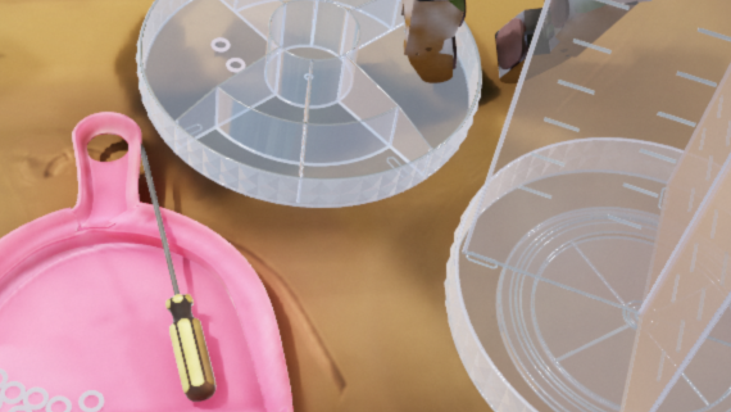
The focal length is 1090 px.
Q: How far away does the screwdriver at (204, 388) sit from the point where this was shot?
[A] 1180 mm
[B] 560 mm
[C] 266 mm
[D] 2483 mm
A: [B] 560 mm
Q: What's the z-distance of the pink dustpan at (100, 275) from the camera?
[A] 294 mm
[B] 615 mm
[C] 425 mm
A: [B] 615 mm
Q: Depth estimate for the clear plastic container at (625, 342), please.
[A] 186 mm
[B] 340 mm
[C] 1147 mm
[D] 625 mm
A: [D] 625 mm
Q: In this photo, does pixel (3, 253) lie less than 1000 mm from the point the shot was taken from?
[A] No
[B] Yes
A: [B] Yes
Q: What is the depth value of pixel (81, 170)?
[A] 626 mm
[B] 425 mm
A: [A] 626 mm
